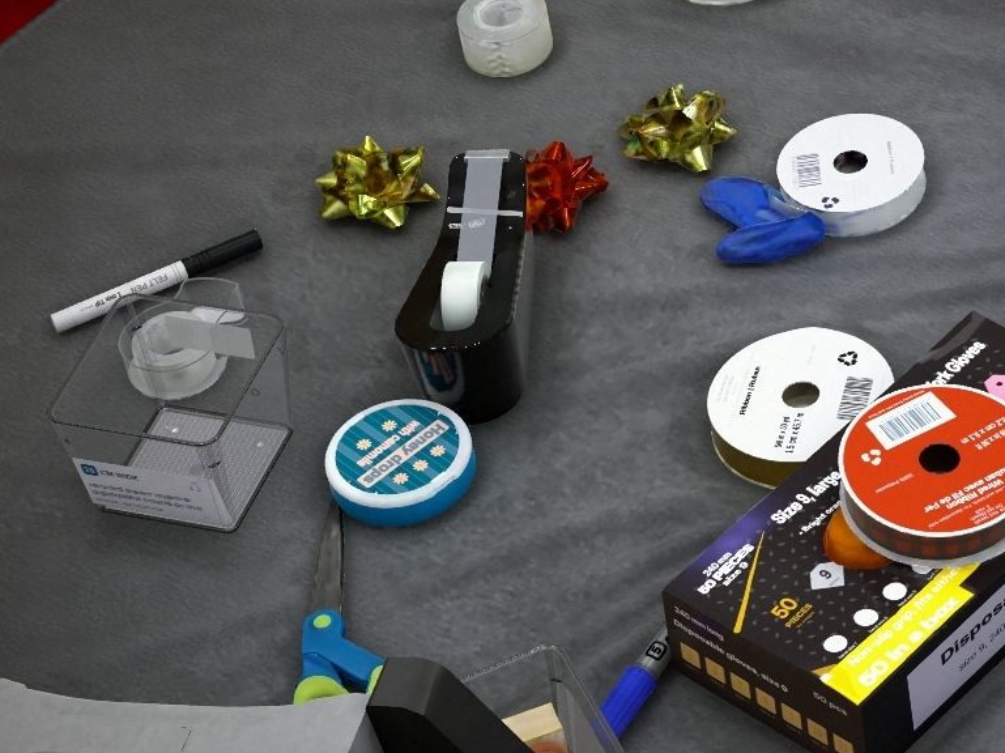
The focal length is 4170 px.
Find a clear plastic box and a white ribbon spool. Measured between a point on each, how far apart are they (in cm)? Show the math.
Clear plastic box: pixel (148, 441), depth ≈ 215.3 cm
White ribbon spool: pixel (829, 164), depth ≈ 232.2 cm
Offset in the image plane ≈ 38.9 cm
Depth offset = 232.2 - 215.3 = 16.9 cm
Distance = sqrt(offset in the image plane^2 + depth offset^2) = sqrt(38.9^2 + 16.9^2) = 42.4 cm
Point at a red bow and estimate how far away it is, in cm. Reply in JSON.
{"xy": [557, 182], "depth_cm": 235.3}
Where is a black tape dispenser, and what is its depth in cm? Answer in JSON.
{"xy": [464, 366], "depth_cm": 219.6}
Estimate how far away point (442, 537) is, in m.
2.179
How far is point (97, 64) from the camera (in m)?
2.509
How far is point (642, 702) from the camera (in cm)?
206.8
